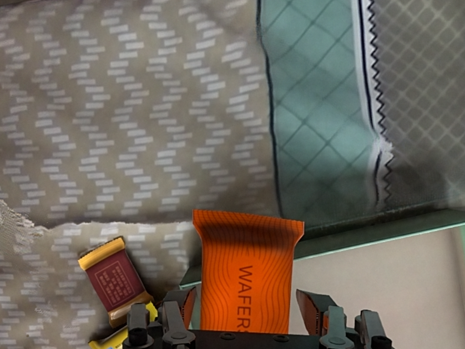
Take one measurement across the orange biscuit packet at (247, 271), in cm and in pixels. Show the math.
Actual span ≈ 5.3 cm
Edges: (202, 269), (292, 274)
Span in pixels = √((292 - 202)² + (274 - 269)²) = 90 px
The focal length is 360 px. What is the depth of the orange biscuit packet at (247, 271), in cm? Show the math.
Depth = focal length × actual span / span in pixels = 360 × 5.3 / 90 = 21.2 cm
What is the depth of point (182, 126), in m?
0.304
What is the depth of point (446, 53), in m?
0.290
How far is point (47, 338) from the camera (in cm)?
32.5
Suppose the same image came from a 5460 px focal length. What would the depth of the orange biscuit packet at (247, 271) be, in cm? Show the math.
Depth = focal length × actual span / span in pixels = 5460 × 5.3 / 90 = 321.5 cm
